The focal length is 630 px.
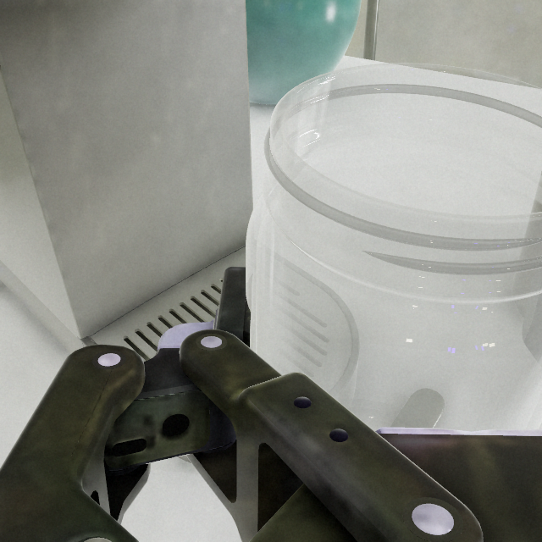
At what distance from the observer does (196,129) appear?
0.276 m

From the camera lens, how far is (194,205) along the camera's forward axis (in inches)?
11.72

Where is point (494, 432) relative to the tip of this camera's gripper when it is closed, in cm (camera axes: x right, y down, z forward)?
(0.5, 2.2, -7.2)

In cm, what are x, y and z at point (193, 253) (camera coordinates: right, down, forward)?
(-3.9, -0.9, 31.3)

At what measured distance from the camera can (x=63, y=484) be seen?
0.276 ft

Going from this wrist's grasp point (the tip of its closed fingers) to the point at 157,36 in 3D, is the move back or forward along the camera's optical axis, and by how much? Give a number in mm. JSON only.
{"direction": "forward", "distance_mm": 67}

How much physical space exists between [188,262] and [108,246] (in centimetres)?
5.1

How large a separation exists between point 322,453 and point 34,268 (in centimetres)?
23.7

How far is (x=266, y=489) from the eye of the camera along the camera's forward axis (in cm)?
10.2

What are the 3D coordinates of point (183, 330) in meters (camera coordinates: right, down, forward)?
(-0.019, 0.013, 0.134)

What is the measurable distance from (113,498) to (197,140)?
7.64 inches

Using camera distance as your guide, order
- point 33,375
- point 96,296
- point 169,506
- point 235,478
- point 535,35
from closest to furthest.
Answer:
point 235,478, point 169,506, point 96,296, point 33,375, point 535,35

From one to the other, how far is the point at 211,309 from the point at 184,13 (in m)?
0.131

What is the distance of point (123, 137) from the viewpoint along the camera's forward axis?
0.251 m

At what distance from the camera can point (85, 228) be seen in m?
0.258

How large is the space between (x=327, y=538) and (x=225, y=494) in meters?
0.038

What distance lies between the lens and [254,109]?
0.529 metres

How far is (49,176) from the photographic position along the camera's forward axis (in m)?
0.235

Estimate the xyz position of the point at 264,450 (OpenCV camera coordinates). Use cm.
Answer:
(-0.1, 2.8, 9.8)

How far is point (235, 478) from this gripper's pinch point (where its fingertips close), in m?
0.076

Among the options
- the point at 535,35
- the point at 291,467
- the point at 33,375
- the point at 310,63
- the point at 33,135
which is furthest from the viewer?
the point at 535,35

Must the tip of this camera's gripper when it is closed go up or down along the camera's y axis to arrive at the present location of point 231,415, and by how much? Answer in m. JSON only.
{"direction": "down", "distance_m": 0.019}

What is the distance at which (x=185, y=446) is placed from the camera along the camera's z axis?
120mm

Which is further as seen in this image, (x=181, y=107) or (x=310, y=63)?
(x=310, y=63)

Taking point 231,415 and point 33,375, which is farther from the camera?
point 33,375

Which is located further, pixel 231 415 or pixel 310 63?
pixel 310 63

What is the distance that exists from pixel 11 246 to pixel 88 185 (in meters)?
0.076
